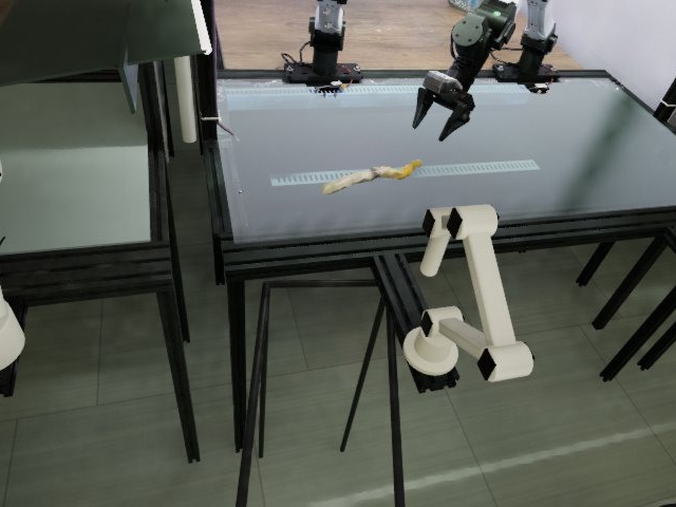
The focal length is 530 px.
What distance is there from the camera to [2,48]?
512 millimetres

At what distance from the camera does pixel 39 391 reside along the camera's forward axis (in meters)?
1.491

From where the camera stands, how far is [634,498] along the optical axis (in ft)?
4.801

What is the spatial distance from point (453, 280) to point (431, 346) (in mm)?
1264

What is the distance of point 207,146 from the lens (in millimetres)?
1111

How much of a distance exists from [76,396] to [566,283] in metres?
1.738

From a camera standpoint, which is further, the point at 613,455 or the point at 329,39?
the point at 613,455

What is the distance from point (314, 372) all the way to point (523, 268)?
96.9 cm

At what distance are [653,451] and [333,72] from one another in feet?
4.758

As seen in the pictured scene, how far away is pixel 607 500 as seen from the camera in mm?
1451

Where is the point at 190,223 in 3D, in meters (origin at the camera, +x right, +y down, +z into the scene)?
(-0.563, -0.115, 2.035)

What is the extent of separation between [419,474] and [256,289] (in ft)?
2.638

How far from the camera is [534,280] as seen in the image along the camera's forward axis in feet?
6.676

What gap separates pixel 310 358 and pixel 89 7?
123.8 cm

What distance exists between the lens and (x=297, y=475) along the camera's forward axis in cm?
140.5

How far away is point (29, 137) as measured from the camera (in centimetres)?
105.3

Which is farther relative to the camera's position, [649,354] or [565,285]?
[565,285]

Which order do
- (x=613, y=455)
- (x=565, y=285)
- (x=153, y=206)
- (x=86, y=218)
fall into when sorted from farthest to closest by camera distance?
(x=565, y=285)
(x=613, y=455)
(x=153, y=206)
(x=86, y=218)

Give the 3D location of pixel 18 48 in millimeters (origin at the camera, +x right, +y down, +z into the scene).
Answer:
(-306, -197, 513)

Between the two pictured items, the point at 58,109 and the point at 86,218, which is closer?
the point at 86,218

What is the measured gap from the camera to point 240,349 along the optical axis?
3.632ft

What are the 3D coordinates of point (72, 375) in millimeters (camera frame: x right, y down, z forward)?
(-763, 351, 1536)

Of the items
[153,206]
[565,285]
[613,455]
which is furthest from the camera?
[565,285]
